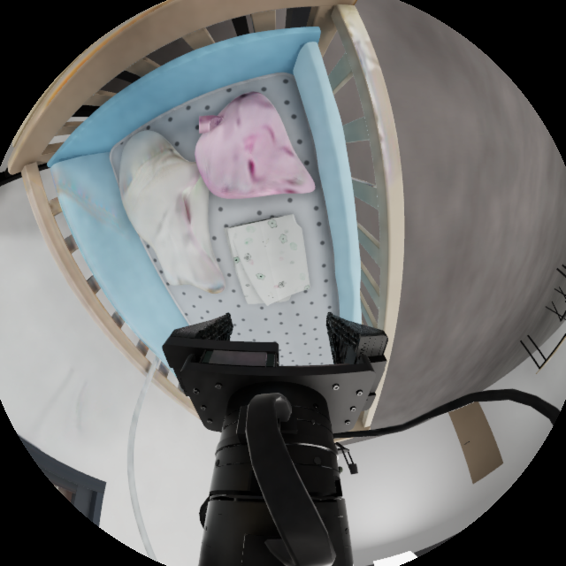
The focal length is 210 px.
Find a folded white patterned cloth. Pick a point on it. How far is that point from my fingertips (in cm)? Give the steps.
Where the fingertips would meet: pixel (279, 320), depth ≈ 19.7 cm
Folded white patterned cloth: pixel (254, 257), depth ≈ 40.7 cm
Forward = object depth - fingertip depth = 40.7 - 19.7 = 21.0 cm
Right of the fingertips ≈ -5.3 cm
Down from the fingertips ≈ -8.4 cm
Straight-line distance = √(forward² + right² + down²) = √(21.0² + (-5.3)² + (-8.4)²) = 23.2 cm
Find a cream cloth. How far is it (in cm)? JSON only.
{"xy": [182, 234], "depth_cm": 35.2}
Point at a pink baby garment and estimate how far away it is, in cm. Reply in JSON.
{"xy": [250, 132], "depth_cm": 26.0}
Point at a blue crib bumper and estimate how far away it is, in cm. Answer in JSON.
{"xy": [120, 277], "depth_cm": 31.7}
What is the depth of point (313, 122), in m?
0.261
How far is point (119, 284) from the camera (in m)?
0.314
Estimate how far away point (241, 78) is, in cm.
22.1
